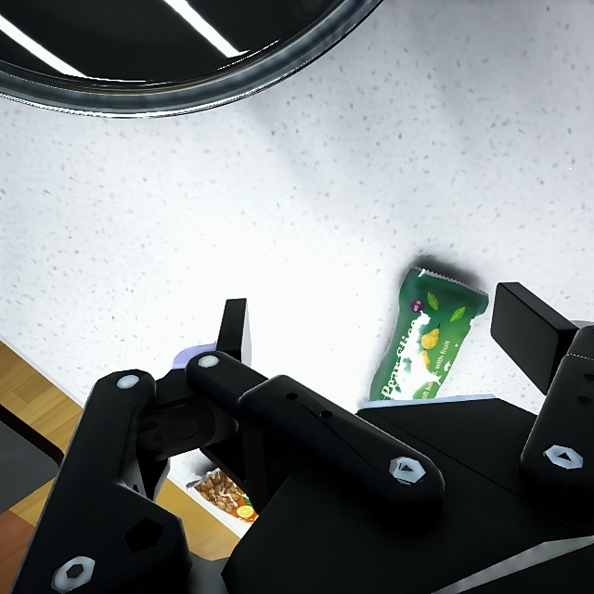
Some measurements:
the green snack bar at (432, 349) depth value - 28.2 cm.
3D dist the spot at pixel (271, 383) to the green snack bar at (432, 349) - 20.7 cm.
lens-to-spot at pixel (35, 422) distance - 139.0 cm.
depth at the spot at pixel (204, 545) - 166.2 cm.
